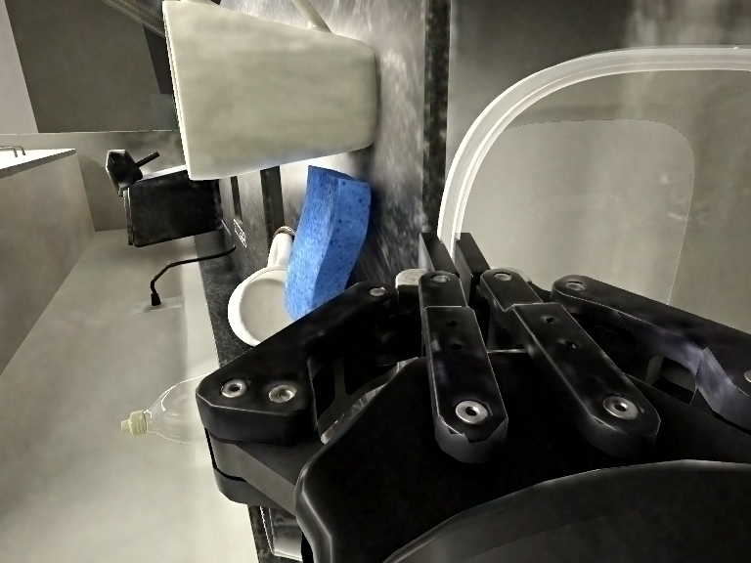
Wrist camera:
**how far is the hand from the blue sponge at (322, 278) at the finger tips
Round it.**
Estimated at 14 centimeters.

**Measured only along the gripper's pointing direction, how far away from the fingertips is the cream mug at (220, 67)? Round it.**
9 centimeters along the approach axis.

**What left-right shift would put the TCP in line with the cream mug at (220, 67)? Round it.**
Probably 10 centimeters left.

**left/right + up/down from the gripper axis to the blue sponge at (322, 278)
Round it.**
Shift 6 centimeters left and 6 centimeters down.

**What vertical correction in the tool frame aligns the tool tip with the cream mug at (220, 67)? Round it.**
Moving 6 centimeters up aligns it.

